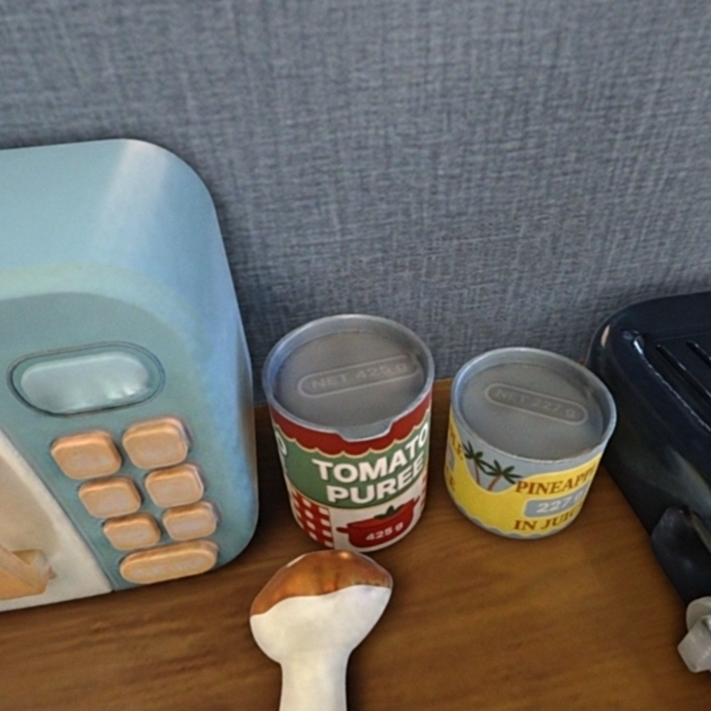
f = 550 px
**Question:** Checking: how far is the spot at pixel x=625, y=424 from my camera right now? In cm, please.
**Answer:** About 24.3 centimeters.

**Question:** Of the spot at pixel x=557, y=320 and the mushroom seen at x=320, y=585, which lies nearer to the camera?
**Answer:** Pretty sure it's the mushroom seen at x=320, y=585.

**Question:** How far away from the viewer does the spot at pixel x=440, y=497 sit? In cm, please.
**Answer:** Looks like 25.9 centimeters.

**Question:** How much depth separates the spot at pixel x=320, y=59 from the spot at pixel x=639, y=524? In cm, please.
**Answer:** Just about 3.5 centimeters.

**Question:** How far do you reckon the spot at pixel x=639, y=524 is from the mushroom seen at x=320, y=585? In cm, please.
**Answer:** About 15.2 centimeters apart.

